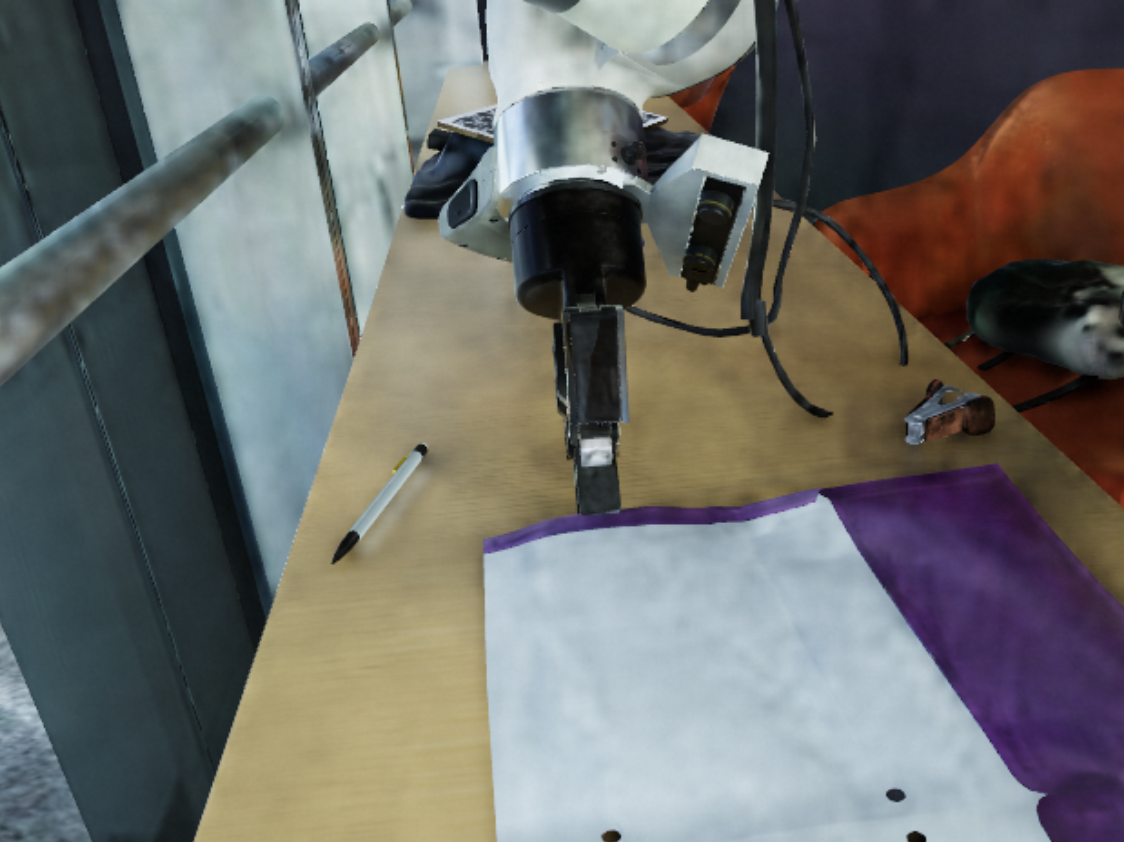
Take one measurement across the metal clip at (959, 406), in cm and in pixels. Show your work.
Actual span ≈ 5.2 cm
Endpoints: (908, 414), (993, 402)
Apparent span = sqrt((993 - 908)^2 + (414 - 402)^2) = 86 px
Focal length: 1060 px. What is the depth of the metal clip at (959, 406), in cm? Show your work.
Distance = focal length * actual span / apparent span = 1060 * 5.2 / 86 = 64.1 cm
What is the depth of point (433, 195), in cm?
136.3
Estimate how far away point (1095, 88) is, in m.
1.573
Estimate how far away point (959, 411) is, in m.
0.650
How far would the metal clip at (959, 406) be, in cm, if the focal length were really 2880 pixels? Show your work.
Distance = focal length * actual span / apparent span = 2880 * 5.2 / 86 = 174.1 cm
